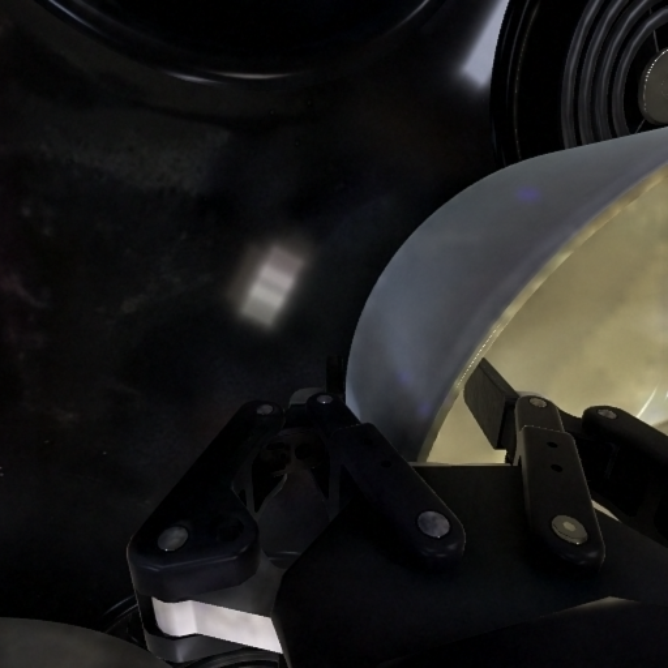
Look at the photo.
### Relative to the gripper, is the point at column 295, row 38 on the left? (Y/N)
Y.

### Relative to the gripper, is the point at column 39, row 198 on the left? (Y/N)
Y.

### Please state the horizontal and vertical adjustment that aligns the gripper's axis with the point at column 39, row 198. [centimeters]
15.0 cm to the left and 7.3 cm up.

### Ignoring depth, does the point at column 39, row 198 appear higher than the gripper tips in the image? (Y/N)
Y.

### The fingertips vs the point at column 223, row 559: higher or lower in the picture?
Higher.

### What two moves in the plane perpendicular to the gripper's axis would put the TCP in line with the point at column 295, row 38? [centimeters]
4.7 cm to the left and 14.0 cm up.

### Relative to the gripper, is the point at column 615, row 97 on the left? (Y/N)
N.

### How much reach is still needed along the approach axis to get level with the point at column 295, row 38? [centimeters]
5.1 cm.

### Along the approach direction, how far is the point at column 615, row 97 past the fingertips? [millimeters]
65 mm.

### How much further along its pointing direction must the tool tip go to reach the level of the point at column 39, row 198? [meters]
0.011 m.

